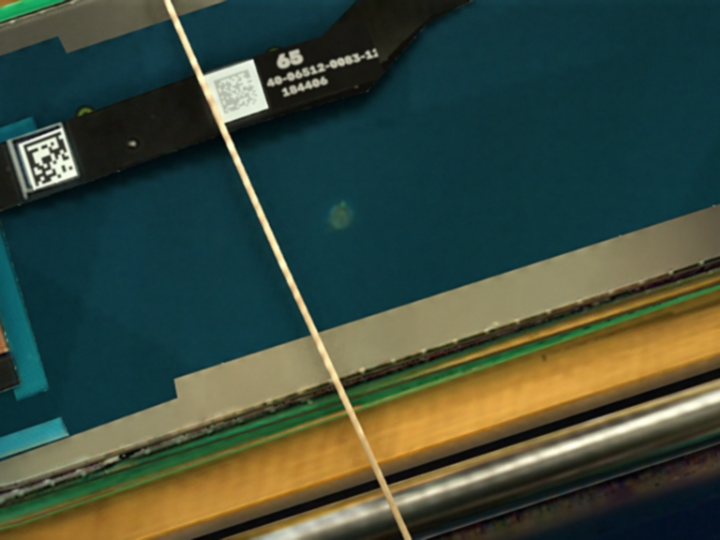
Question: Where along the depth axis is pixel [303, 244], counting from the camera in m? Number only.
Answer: 0.448

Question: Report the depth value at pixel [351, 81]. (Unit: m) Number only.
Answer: 0.452

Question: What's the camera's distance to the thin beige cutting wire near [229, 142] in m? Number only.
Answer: 0.448

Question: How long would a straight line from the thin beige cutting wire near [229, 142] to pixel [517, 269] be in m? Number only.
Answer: 0.049

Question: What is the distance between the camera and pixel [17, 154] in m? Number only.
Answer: 0.452

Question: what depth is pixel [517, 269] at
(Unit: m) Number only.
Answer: 0.446

